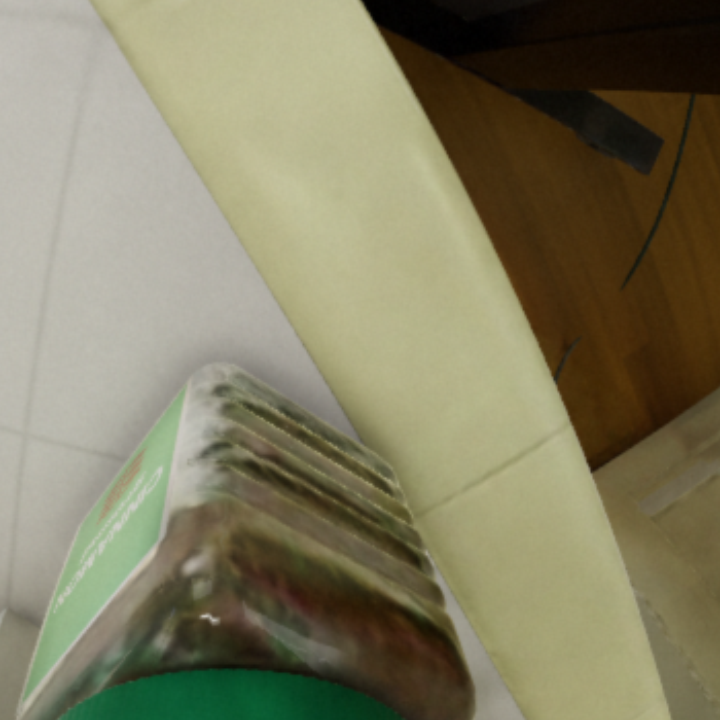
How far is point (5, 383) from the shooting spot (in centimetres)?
17.2

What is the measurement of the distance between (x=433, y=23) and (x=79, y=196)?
84.7cm

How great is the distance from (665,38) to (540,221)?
0.713 m

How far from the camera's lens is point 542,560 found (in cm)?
21.7

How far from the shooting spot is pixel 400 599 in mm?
125

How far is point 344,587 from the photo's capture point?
11.6 centimetres

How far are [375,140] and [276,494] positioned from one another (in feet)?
0.283

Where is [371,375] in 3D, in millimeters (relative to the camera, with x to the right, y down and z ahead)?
(3, 4, 184)

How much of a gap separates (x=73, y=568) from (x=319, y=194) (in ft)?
0.348

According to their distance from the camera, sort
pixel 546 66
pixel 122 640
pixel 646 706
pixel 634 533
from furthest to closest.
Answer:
pixel 634 533, pixel 546 66, pixel 646 706, pixel 122 640

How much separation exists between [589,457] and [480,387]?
122.2cm

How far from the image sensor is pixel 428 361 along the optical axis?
0.608ft

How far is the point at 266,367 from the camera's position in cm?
18.2

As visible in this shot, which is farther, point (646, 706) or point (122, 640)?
point (646, 706)

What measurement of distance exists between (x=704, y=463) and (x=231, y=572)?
1.296 metres

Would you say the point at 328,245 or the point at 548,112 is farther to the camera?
the point at 548,112

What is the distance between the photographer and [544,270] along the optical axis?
3.848ft

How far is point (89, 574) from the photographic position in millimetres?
133

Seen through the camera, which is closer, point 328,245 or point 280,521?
point 280,521

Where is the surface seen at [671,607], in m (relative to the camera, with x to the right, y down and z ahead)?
(0.488, 0.378, 0.984)

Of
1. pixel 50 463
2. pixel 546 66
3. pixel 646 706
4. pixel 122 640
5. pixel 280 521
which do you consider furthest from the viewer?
pixel 546 66

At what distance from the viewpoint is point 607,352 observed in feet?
4.101

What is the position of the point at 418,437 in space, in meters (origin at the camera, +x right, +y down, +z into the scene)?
(0.016, 0.021, 0.192)
